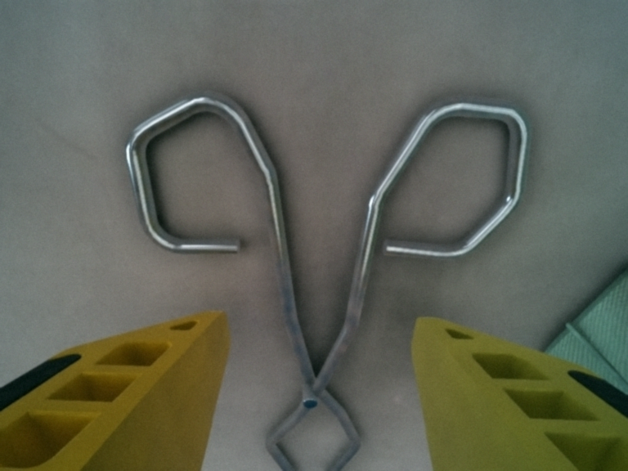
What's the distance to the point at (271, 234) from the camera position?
About 3.9 inches.
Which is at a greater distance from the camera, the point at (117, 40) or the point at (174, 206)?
The point at (174, 206).
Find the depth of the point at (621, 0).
About 3.0 inches.
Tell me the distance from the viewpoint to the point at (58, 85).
About 3.2 inches.
